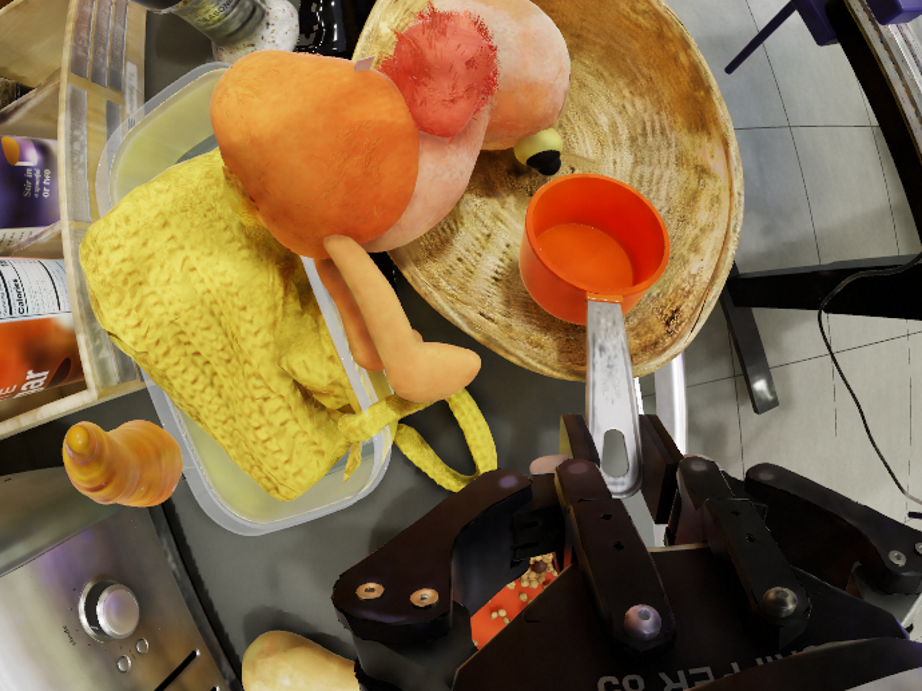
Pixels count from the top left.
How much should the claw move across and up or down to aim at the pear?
Left: 16.0 centimeters and down: 18.9 centimeters

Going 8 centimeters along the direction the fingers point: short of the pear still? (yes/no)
No

